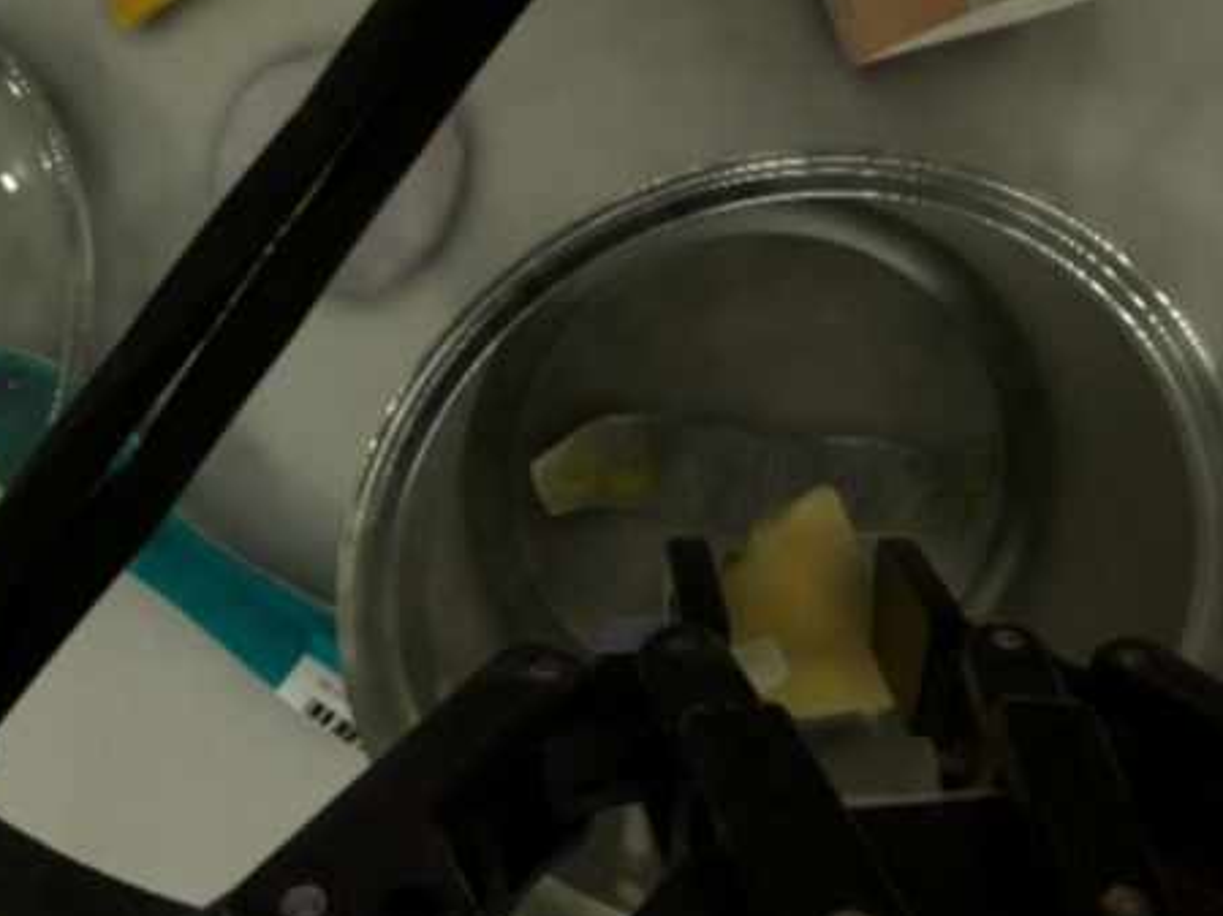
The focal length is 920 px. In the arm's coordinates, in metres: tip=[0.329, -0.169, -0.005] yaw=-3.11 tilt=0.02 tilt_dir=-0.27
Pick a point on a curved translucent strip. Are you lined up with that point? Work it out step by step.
Curved translucent strip: at (917, 479)
Spot straight below the gripper: (741, 452)
Gap right in the picture ≈ 0.050 m
Gap up in the picture ≈ -0.007 m
Picture right, in the arm's axes = (cos(yaw), sin(yaw)) = (cos(-3.11), sin(-3.11)) = (-1.000, -0.032)
Picture up, in the arm's axes = (-sin(yaw), cos(yaw)) = (0.032, -1.000)
Move = gap right × picture right + gap up × picture up = 0.050 × (-1.000, -0.032) + (-0.007) × (0.032, -1.000) = (-0.050, 0.005) m
Target = tip + move = (0.329, -0.169) + (-0.050, 0.005) = (0.279, -0.164) m
Length of the move = √((-0.050)² + 0.005²) = 0.050 m
Lined up (within 0.02 m)? 0.050 ≥ 0.02, so no
